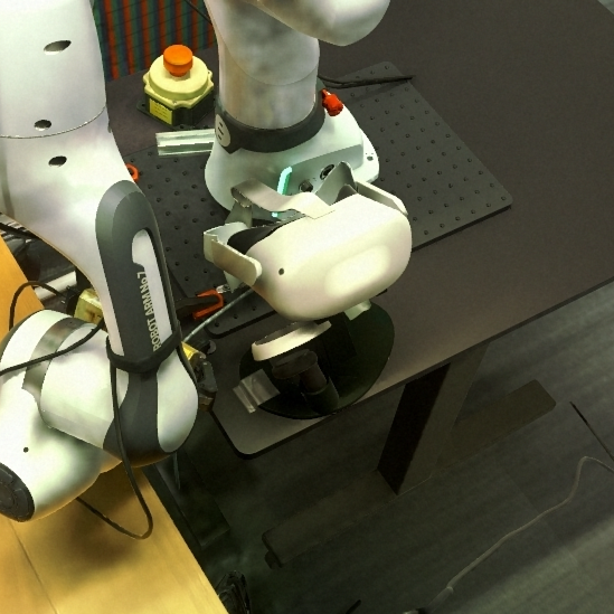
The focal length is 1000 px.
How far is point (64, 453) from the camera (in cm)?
87.9
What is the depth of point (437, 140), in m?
1.381
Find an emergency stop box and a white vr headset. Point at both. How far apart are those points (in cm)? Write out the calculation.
Emergency stop box: at (171, 91), depth: about 132.3 cm
White vr headset: at (366, 225), depth: about 100.0 cm
Gap across the image: about 31.2 cm
Depth gap = 132.3 - 100.0 = 32.3 cm
Straight-line distance = sqrt(gap across the image^2 + depth gap^2) = sqrt(31.2^2 + 32.3^2) = 44.9 cm
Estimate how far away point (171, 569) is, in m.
1.010
